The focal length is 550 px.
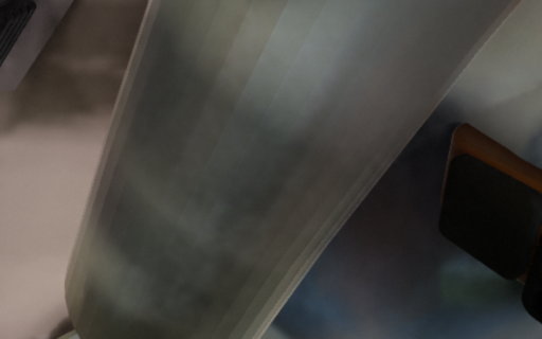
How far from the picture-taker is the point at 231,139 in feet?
0.30

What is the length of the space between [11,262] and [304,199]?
142mm

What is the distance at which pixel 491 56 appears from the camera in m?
0.11

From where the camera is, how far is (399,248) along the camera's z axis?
5.74 inches

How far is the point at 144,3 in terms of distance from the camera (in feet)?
0.41

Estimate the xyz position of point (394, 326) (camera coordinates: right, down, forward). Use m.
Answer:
(0.035, 0.044, 0.155)

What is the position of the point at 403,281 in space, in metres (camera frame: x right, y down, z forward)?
(0.035, 0.029, 0.144)

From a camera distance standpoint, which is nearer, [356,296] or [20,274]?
[356,296]

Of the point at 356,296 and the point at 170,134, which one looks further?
the point at 356,296

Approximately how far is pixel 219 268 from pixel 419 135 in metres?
0.06

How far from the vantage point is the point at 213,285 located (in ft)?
0.38

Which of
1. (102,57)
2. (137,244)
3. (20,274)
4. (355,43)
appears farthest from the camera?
(20,274)

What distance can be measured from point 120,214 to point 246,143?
38mm

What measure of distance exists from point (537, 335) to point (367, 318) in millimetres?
47

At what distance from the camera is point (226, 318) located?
123 mm

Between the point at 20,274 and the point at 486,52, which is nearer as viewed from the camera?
the point at 486,52

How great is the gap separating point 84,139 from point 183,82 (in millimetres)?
82

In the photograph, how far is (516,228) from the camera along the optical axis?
0.11 m

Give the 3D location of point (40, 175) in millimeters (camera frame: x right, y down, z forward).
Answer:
(-70, 2, 167)

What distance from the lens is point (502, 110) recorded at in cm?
11.7

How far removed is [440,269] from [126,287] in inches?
2.86

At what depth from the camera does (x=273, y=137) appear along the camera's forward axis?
0.09 m

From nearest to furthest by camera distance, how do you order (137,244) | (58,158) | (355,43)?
(355,43), (137,244), (58,158)
